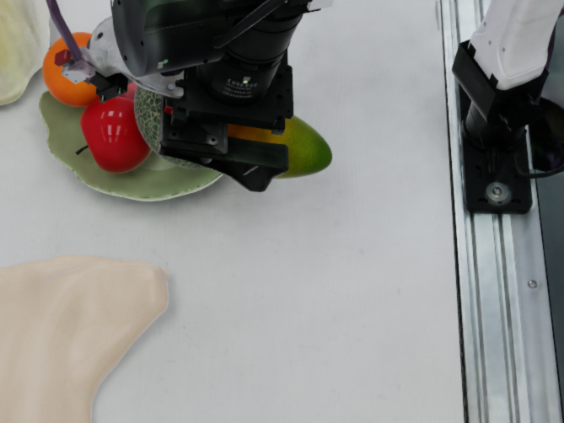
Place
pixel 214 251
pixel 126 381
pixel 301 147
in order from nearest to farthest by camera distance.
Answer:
pixel 301 147 < pixel 126 381 < pixel 214 251

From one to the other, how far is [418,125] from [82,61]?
0.474 meters

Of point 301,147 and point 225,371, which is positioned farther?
point 225,371

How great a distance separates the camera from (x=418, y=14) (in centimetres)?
115.4

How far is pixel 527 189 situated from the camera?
1.022 metres

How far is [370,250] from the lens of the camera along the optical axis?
1006mm

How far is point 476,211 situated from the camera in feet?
3.338

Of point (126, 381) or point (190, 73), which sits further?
point (126, 381)

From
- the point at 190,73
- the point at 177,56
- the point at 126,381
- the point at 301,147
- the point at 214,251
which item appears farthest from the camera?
the point at 214,251

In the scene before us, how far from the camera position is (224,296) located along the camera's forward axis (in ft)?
3.219

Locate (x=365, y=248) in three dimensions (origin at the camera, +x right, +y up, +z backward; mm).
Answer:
(86, -39, -1007)

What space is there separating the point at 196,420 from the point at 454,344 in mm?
261

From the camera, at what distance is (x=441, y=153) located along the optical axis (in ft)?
3.484

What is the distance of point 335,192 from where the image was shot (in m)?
1.038

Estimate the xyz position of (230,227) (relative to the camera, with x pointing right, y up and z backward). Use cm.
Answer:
(-5.3, -1.7, -101.8)

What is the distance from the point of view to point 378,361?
37.32 inches

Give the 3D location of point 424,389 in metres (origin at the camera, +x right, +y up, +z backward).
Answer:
(0.137, -0.172, -0.935)

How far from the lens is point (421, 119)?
1083 mm

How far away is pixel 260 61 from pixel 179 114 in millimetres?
80

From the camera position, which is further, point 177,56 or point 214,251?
point 214,251

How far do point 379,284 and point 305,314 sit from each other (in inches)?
3.25

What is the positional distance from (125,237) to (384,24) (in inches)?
15.58

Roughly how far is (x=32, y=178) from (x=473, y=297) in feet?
1.565
